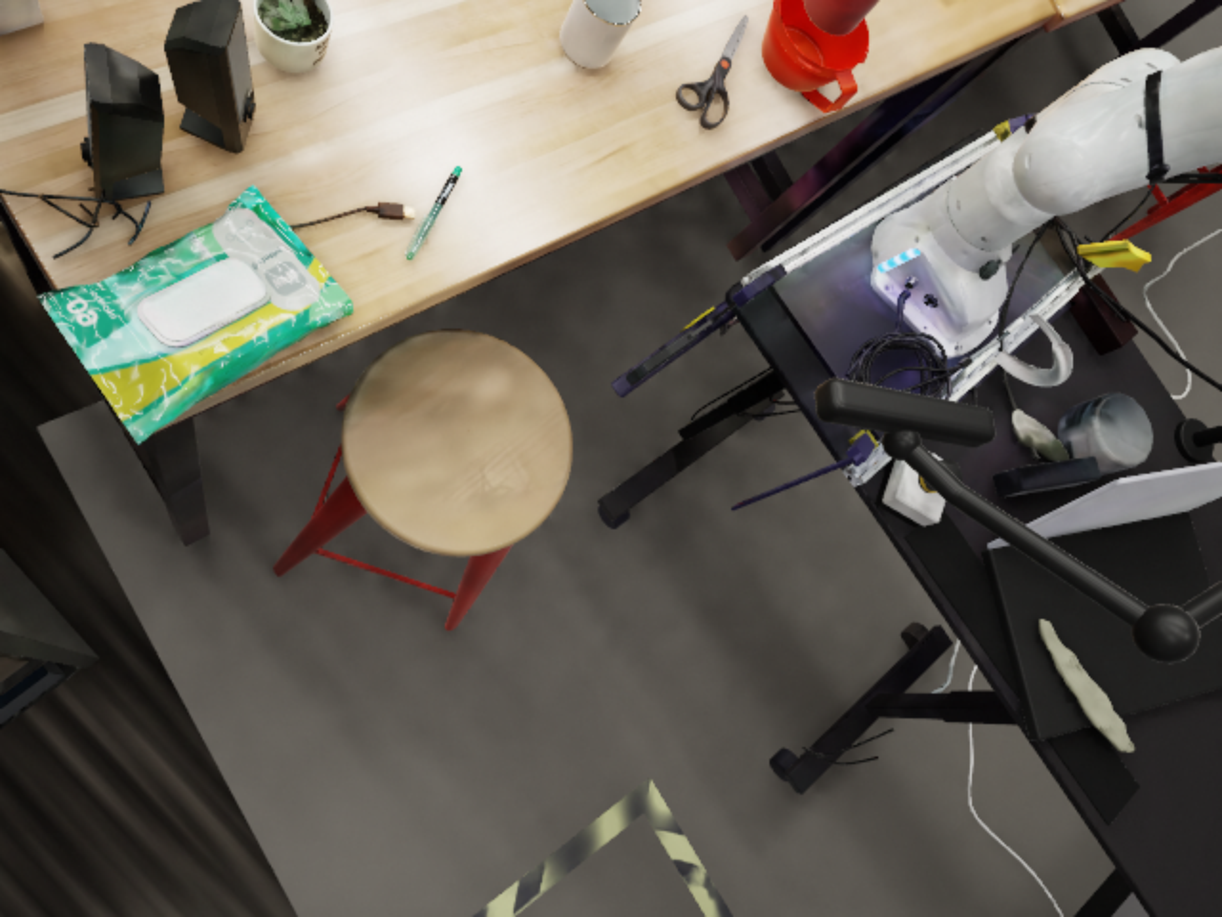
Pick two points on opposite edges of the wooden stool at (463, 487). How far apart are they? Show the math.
True size ≈ 30.3 cm
Opposite edges: (341, 439), (545, 519)
Size in pixels = sqrt((545 - 341)^2 + (519 - 439)^2) = 219 px
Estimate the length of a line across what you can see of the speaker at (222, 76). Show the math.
True size ≈ 7.5 cm
Opposite edges: (173, 83), (251, 72)
Size in pixels = sqrt((251 - 173)^2 + (83 - 72)^2) = 79 px
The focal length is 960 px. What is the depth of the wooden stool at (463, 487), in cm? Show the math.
Depth = focal length * true size / size in pixels = 960 * 30.3 / 219 = 132.8 cm
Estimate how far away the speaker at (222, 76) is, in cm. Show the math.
Depth = focal length * true size / size in pixels = 960 * 7.5 / 79 = 91.1 cm
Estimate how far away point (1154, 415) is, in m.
1.480
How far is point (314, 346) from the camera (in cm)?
99.4
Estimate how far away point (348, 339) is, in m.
1.026
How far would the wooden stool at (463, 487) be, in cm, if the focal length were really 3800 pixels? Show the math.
Depth = focal length * true size / size in pixels = 3800 * 30.3 / 219 = 525.8 cm
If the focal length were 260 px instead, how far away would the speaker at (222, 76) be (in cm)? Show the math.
Depth = focal length * true size / size in pixels = 260 * 7.5 / 79 = 24.7 cm
